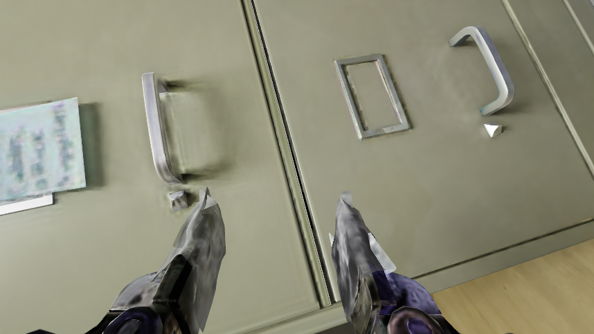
Does the paper note near x=36, y=164 lie on the left-hand or right-hand side of the gripper? Answer in a sentence.
Answer: It's left for the paper note near x=36, y=164.
Alignment to the surface at x=401, y=40, two components please: lateral and vertical. Answer in a sentence.
Answer: Move 133mm to the right and 68mm up.
Please estimate the fingertips' distance from the surface at x=75, y=265. Tell me briefly.
Answer: 174mm in a straight line.
What's the distance between the gripper's fingertips and the surface at x=122, y=8? Tell me briefly.
Answer: Around 263mm to the surface at x=122, y=8.
camera to the paper note near x=36, y=164 distance pls
Tell me briefly.
Answer: Estimated at 177mm.
Would moving the gripper 100mm in its pointing direction leave it still before the surface at x=401, y=40?
Answer: Yes
